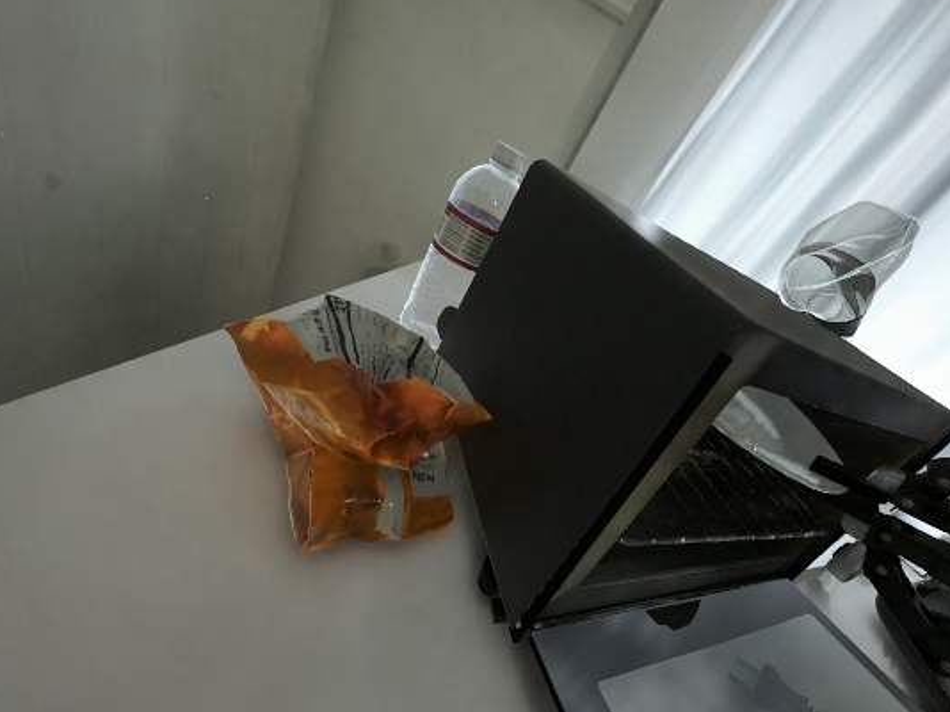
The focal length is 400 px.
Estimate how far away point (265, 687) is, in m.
0.159
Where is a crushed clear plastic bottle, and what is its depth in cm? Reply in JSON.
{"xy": [860, 237], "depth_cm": 25.1}
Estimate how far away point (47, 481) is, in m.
0.176
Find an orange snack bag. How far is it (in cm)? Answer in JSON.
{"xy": [354, 403], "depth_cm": 18.2}
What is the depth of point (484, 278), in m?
0.292
